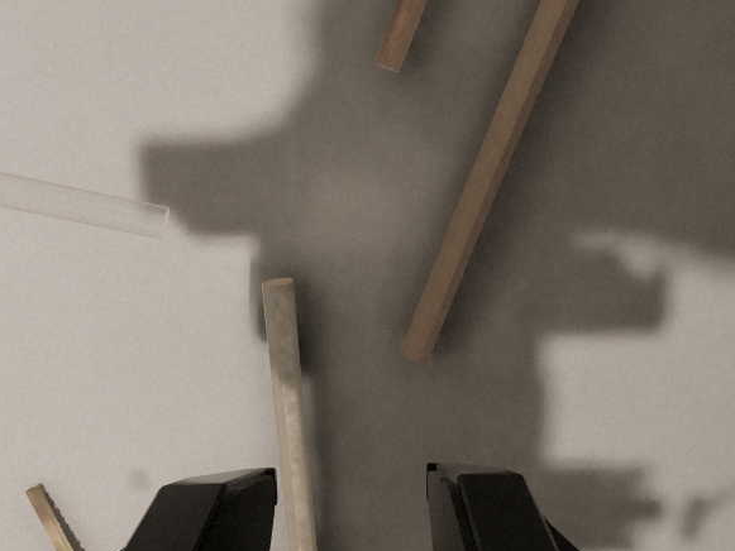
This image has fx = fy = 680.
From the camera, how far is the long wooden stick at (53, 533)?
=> 0.152 metres.
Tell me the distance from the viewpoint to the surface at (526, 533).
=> 0.063 metres.
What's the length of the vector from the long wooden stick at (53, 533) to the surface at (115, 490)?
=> 0.016 metres.
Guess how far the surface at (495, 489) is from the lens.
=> 0.071 metres.
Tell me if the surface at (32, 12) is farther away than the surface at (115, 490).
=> No.
